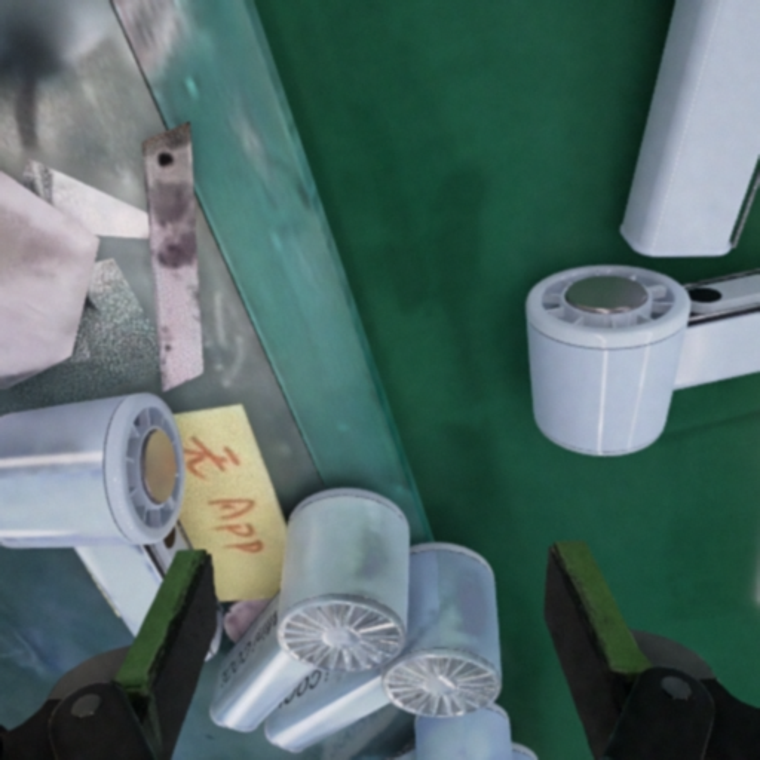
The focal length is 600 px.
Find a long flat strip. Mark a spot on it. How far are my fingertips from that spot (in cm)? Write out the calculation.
Where the fingertips would meet: at (380, 556), depth ~ 15.4 cm
Long flat strip: at (169, 171), depth ~ 21.0 cm
Forward = object depth - fingertip depth = 21.0 - 15.4 = 5.6 cm
Right of the fingertips ~ -7.3 cm
Down from the fingertips ~ -11.8 cm
Distance = sqrt(forward**2 + right**2 + down**2) = sqrt(5.6**2 + (-7.3)**2 + (-11.8)**2) = 15.0 cm
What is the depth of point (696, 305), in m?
0.235
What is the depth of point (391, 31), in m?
0.211
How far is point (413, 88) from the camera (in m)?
0.220
